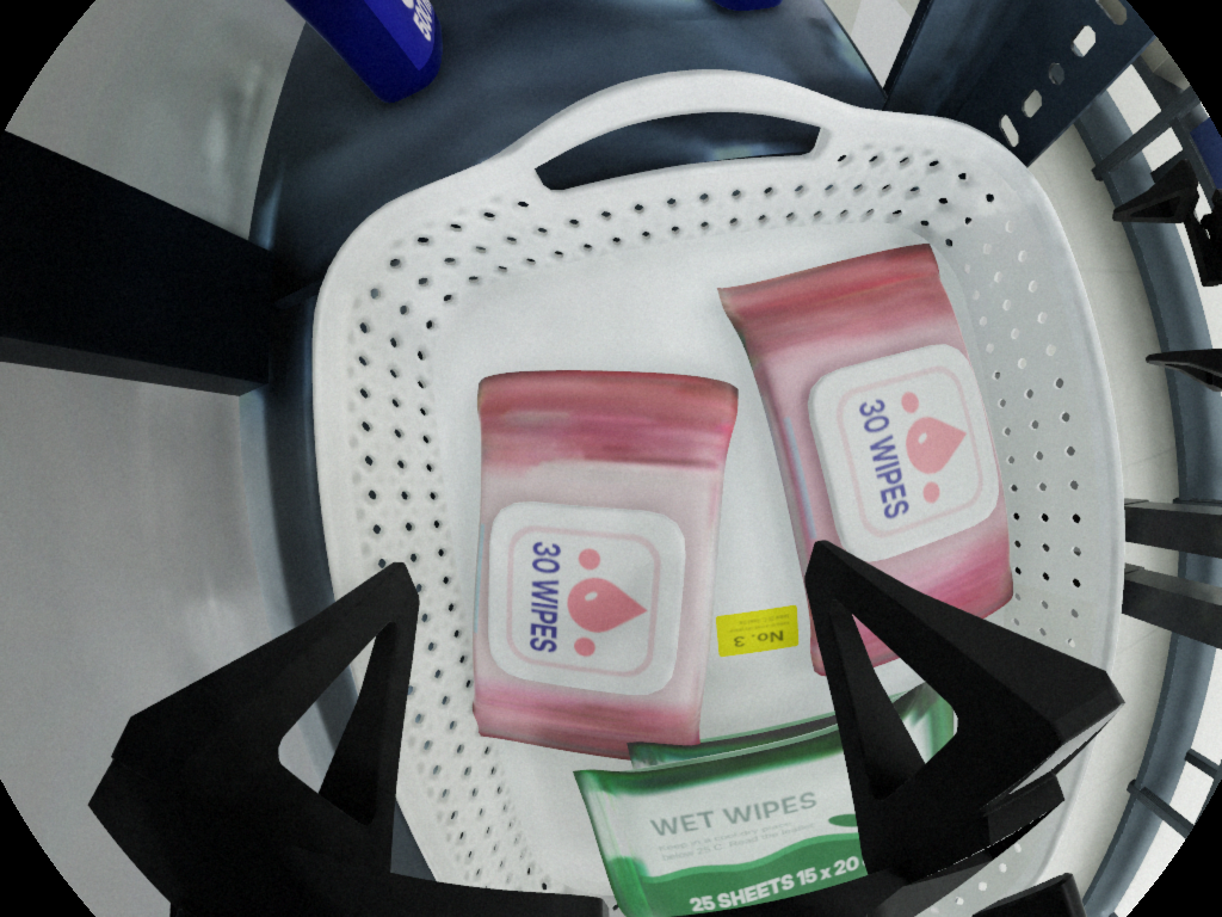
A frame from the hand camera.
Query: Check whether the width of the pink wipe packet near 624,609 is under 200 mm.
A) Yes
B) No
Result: A)
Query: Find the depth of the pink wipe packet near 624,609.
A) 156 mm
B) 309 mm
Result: A)
